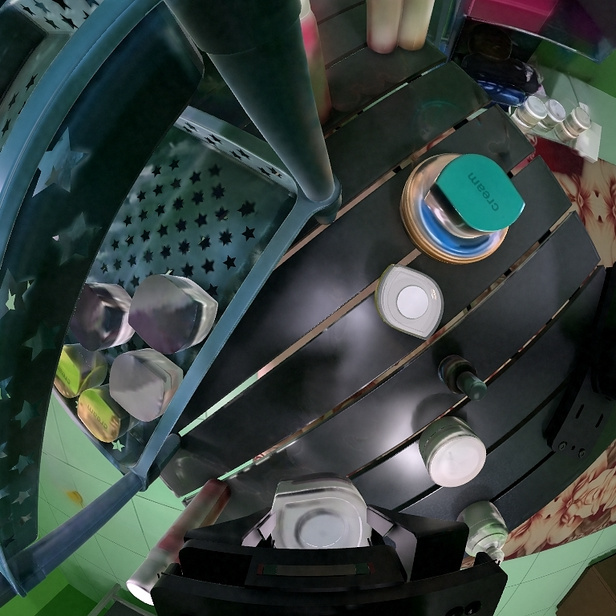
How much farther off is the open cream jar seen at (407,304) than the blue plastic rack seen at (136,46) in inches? 6.5 inches
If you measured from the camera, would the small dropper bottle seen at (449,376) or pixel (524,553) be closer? the small dropper bottle seen at (449,376)
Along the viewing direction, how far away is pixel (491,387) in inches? 8.9 inches
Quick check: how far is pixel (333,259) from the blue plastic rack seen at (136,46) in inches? 8.4 inches
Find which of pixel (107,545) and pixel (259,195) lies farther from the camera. pixel (107,545)
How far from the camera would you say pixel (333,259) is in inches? 9.5 inches
